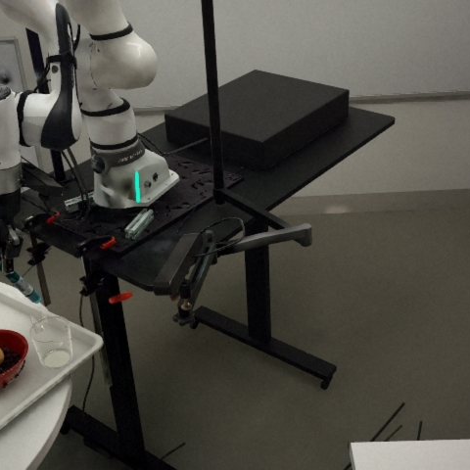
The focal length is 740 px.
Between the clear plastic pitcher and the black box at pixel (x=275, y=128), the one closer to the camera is the clear plastic pitcher.
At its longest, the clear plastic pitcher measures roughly 0.11 m.
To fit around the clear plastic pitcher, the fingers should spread 0.08 m.
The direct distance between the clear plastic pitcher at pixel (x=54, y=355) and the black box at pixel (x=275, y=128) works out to 0.89 m.
